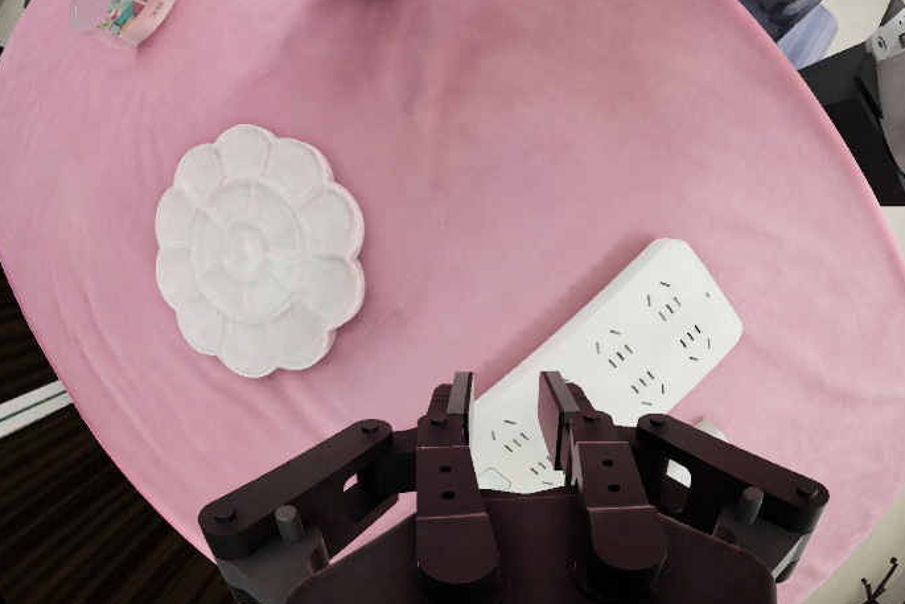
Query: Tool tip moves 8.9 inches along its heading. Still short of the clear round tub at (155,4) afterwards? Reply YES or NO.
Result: NO
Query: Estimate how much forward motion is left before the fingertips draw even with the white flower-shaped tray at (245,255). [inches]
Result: Around 4.2 inches forward.
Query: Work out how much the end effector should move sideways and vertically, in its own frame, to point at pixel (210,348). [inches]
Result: It's 8.2 inches left and 1.0 inches down in the gripper's frame.
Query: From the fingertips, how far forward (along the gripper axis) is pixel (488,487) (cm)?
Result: 8.5 centimetres or so.
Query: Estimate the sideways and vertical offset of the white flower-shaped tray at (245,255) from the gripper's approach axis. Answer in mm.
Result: Move 170 millimetres left and 43 millimetres up.
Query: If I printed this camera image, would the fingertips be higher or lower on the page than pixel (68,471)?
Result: In the camera image, the fingertips appear higher than pixel (68,471).
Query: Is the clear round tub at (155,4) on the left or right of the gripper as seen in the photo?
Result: That's left.
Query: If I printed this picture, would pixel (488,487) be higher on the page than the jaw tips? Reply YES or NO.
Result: NO.
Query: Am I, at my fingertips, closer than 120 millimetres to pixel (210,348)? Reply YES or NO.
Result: NO
